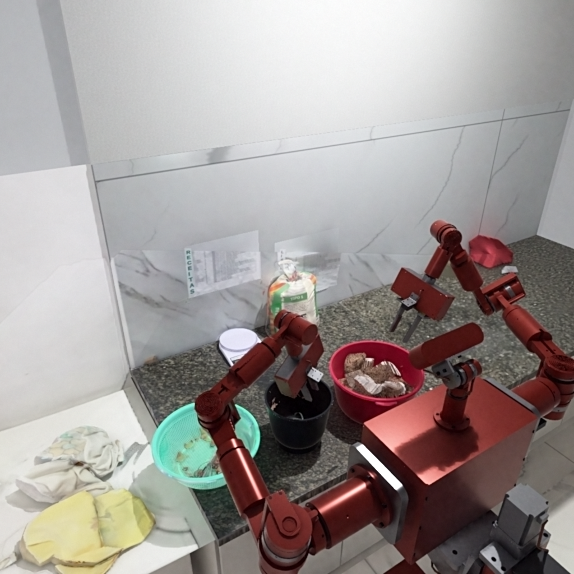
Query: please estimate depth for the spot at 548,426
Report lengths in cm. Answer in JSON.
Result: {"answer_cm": 242}
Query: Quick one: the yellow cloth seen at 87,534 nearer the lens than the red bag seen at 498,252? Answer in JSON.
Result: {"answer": true}
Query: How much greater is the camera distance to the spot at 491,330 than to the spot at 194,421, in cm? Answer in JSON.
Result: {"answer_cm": 53}
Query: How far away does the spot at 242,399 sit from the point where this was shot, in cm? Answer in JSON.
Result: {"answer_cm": 166}
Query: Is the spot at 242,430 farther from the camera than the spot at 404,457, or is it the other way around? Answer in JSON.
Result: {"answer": "spot at 242,430"}
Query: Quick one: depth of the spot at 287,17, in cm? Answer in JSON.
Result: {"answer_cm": 156}
